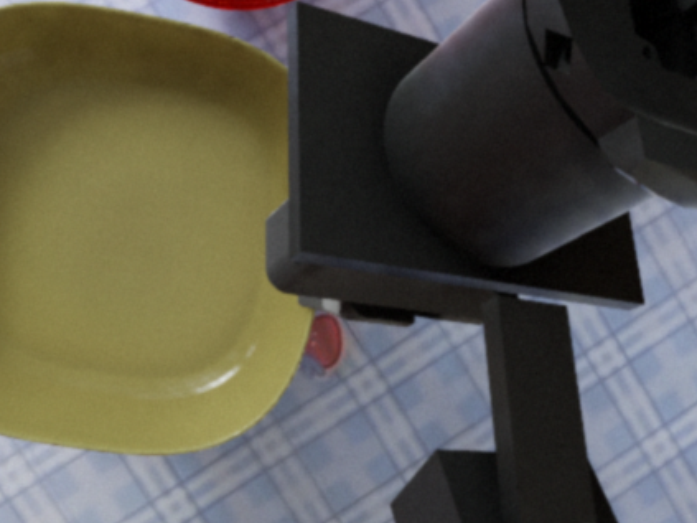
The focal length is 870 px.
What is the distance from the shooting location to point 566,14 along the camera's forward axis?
152 mm

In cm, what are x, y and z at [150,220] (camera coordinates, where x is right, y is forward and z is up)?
(-7.2, 32.0, 1.5)

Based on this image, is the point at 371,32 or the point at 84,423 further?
the point at 84,423

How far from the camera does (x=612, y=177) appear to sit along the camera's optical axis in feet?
0.55

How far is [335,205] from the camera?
196mm

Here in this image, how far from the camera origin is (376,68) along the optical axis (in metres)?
0.21

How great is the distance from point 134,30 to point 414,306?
0.14 meters

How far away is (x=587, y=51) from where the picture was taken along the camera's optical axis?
15.2 centimetres

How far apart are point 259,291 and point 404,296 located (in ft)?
0.36

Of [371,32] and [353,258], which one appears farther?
[371,32]

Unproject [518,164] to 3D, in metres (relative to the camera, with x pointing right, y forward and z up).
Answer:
(0.035, 0.176, 0.020)

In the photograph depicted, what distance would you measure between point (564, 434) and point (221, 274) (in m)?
0.17

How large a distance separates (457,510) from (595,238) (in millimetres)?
92

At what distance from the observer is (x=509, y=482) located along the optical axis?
178 millimetres

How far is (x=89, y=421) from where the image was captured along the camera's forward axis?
30.8 cm

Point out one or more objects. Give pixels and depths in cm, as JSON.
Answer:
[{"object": "green square dish", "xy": [4, 159], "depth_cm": 31.5}]

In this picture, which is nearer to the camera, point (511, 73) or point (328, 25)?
point (511, 73)

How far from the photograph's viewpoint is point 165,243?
321mm
